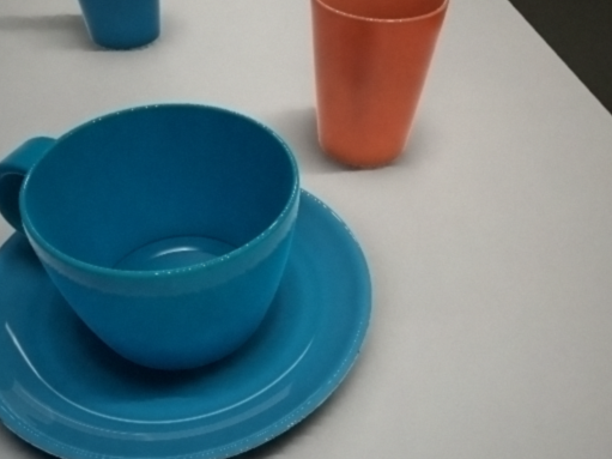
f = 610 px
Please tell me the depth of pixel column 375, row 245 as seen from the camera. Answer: 180 millimetres.
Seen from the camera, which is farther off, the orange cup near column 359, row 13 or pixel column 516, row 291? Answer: The orange cup near column 359, row 13.
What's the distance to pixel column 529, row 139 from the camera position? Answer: 223 millimetres.
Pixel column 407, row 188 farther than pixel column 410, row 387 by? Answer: 55 millimetres.
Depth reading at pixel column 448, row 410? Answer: 140 millimetres.
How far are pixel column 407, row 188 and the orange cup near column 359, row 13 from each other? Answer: 61 millimetres.
